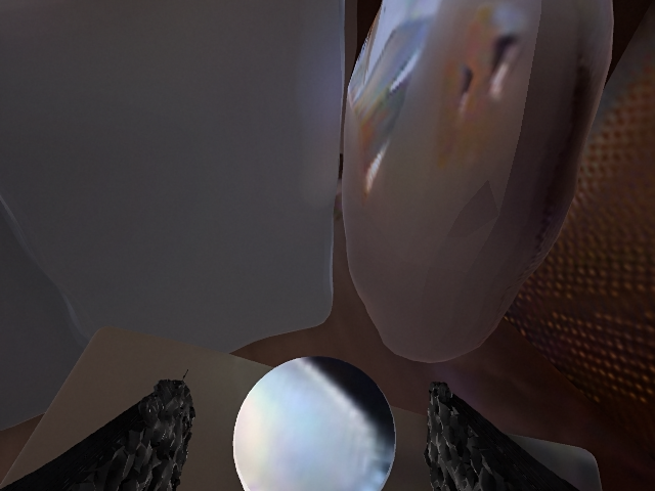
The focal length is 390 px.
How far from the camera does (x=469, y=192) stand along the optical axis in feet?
0.570

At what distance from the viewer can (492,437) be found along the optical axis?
6.9 cm

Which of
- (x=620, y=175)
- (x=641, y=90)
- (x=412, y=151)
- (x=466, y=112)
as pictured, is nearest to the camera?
(x=466, y=112)

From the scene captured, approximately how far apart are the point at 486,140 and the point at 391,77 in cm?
5.7

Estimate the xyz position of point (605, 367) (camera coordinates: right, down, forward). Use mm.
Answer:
(207, 91, 290)

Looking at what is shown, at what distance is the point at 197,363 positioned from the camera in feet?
0.407

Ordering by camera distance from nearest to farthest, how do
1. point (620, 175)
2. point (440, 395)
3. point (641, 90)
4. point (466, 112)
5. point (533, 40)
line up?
point (440, 395) → point (533, 40) → point (466, 112) → point (641, 90) → point (620, 175)

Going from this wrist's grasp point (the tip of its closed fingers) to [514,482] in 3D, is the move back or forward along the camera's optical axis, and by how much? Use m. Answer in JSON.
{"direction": "back", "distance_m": 0.039}

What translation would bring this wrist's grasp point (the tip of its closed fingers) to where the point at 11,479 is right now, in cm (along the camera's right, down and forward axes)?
(-7.4, 2.0, 0.2)

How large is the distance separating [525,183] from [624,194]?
0.121 metres

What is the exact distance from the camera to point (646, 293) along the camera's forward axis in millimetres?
241

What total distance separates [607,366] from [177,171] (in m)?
0.323

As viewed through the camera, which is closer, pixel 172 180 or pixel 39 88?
pixel 39 88

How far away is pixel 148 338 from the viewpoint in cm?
13.0

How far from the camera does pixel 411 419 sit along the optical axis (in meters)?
0.115

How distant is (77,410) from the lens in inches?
4.33

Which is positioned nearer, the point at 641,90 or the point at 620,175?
the point at 641,90

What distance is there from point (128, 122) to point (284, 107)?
0.070m

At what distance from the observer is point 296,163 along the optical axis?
0.215 metres

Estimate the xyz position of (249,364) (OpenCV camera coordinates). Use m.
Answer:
(-0.025, 0.038, 0.126)

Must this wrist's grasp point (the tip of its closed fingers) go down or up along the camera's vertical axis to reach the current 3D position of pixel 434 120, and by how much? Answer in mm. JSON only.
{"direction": "up", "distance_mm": 93}

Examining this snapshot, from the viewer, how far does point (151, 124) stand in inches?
6.87

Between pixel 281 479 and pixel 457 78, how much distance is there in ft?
0.490

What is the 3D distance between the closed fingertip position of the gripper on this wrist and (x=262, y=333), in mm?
236

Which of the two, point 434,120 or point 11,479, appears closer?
point 11,479

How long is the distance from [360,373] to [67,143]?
0.161m

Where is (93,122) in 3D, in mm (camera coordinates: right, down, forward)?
(-99, -52, 166)
